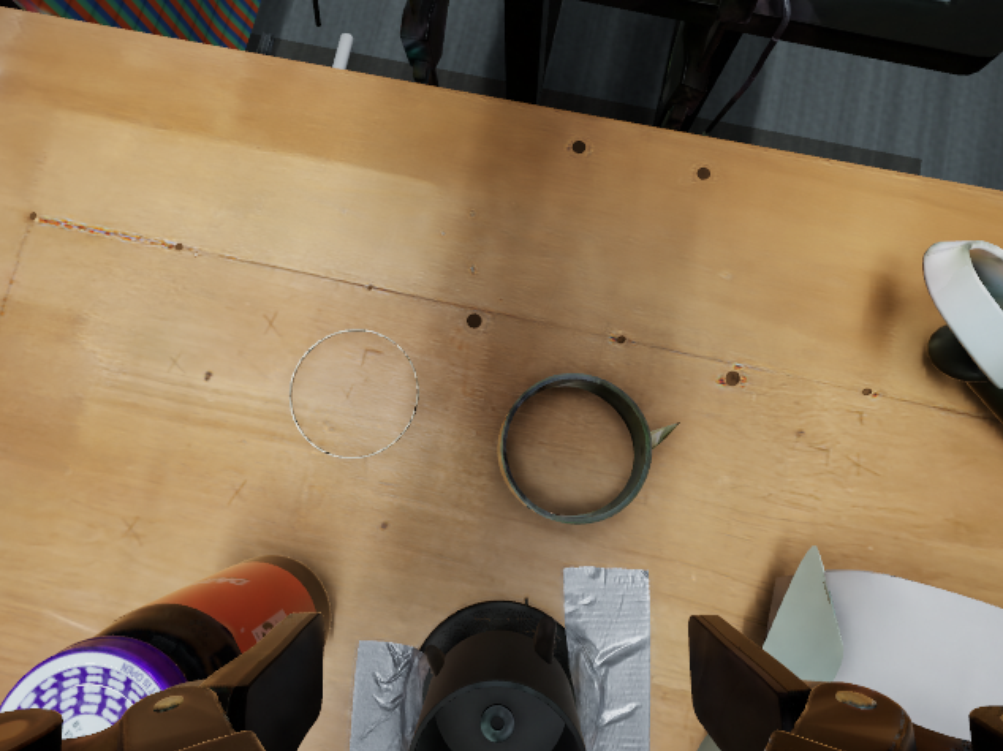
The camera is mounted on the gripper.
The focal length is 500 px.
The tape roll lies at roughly 11.2 inches from the camera.
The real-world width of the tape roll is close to 3.3 inches.
